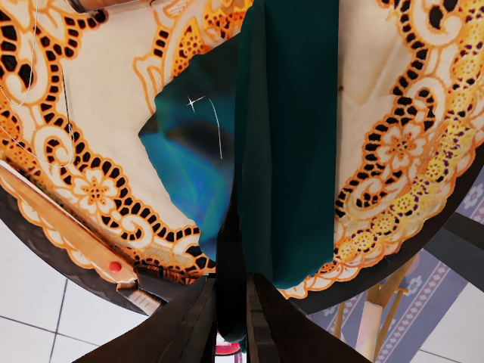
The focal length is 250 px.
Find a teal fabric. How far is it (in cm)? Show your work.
Position in the image: (235, 167)
Endpoints: (233, 343), (239, 32)
Size in the image = √((239 − 233)² + (343 − 32)²) = 311 px
Real size ≈ 9.8 cm
Depth = focal length × real size / size in the image = 250 × 9.8 / 311 = 7.9 cm
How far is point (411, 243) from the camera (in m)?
0.22
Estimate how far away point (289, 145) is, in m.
0.15
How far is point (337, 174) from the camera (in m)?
0.20
